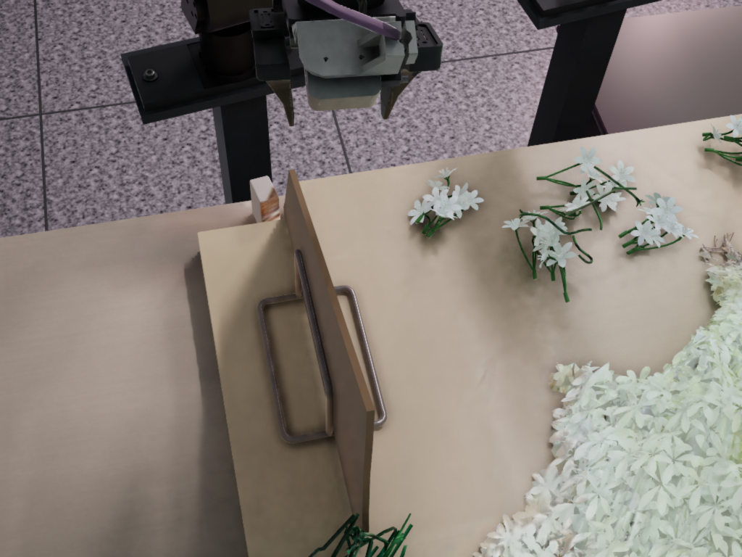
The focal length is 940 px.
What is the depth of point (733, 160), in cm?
98.6
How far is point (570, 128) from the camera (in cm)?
130.5
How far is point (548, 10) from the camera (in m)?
1.070
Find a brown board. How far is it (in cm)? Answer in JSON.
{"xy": [356, 430], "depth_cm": 63.2}
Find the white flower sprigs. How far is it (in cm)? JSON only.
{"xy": [445, 207], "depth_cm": 90.2}
